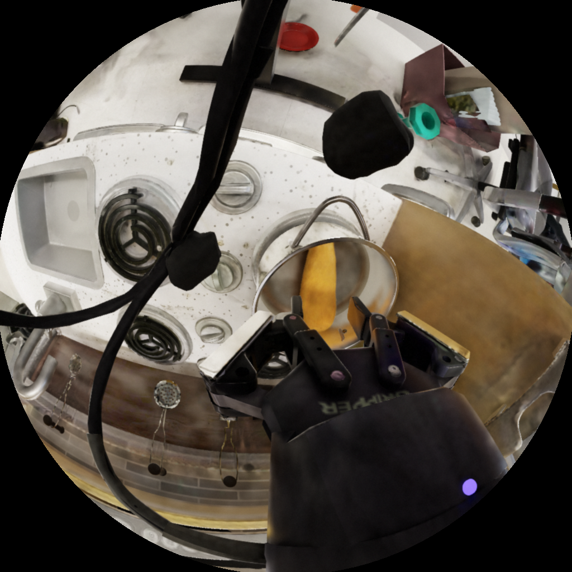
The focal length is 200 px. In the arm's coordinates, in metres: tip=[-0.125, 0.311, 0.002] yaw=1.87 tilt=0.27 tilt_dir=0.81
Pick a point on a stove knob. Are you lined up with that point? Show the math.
Stove knob: at (206, 334)
Spot straight below the gripper: (320, 295)
Offset right in the picture ≈ -0.134 m
Offset up in the picture ≈ -0.091 m
Picture right, in the arm's axes = (cos(yaw), sin(yaw)) = (cos(1.87), sin(1.87)) = (-0.295, 0.956)
Picture up, in the arm's axes = (-sin(yaw), cos(yaw)) = (-0.956, -0.295)
Move = offset right × picture right + offset up × picture up = -0.134 × (-0.295, 0.956) + (-0.091) × (-0.956, -0.295) = (0.127, -0.101) m
Goal = tip + move = (-0.125, 0.311) + (0.127, -0.101) = (0.002, 0.210) m
Length of the move = √(0.127² + (-0.101)²) = 0.162 m
Lined up (within 0.02 m)? 0.162 ≥ 0.02, so no
